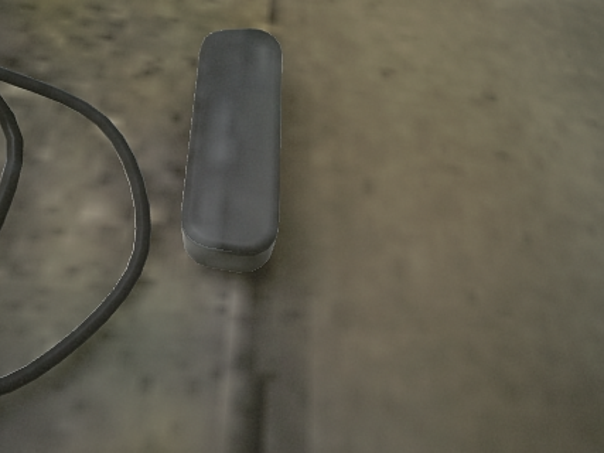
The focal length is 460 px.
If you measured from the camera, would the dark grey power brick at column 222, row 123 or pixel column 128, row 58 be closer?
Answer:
dark grey power brick at column 222, row 123
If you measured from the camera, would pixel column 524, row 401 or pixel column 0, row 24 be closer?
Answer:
pixel column 524, row 401
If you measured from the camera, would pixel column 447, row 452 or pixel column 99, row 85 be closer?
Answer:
pixel column 447, row 452
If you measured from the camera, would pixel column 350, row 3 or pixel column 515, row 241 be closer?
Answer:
pixel column 515, row 241
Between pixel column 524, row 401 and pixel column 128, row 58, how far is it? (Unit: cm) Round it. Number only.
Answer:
23
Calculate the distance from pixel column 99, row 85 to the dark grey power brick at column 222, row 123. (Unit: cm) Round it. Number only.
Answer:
7
